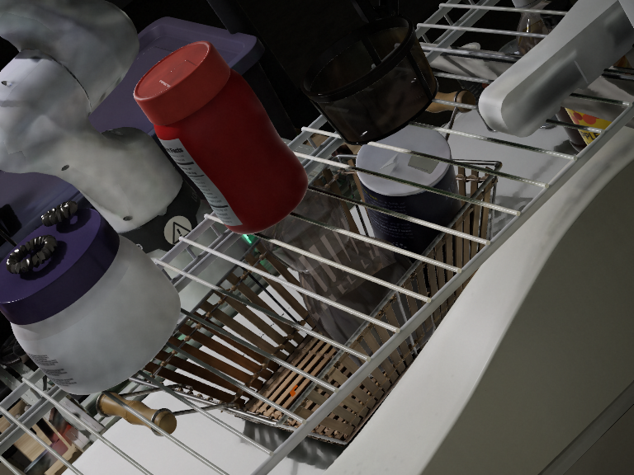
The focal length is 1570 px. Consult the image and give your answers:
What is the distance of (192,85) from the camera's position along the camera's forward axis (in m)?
1.008

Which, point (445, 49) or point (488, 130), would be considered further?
point (488, 130)

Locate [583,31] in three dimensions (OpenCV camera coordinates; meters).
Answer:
(0.166, -0.128, 0.976)

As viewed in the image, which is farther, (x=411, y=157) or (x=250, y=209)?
(x=411, y=157)

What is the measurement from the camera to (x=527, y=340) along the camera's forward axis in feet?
3.880

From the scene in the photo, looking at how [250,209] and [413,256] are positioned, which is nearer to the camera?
[413,256]

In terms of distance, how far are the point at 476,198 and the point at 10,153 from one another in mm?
618

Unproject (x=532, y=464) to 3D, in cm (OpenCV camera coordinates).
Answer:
(16.6, 17.5, 120.6)

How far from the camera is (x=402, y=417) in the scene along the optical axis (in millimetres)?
1217

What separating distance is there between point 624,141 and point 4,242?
1.189m

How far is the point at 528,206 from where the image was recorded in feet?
3.018

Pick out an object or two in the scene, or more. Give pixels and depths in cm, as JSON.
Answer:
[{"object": "small dark container", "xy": [352, 83], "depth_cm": 105.8}, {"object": "white jar", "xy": [104, 358], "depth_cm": 99.9}, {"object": "long pale bar", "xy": [530, 94], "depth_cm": 97.0}]

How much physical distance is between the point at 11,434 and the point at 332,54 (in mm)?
351

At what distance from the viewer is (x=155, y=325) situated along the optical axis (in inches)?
39.82

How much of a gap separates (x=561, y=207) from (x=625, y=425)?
7.49 inches

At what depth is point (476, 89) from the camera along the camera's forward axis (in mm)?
1654

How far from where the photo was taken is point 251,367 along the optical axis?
60.41 inches

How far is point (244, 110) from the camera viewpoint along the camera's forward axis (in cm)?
102.8
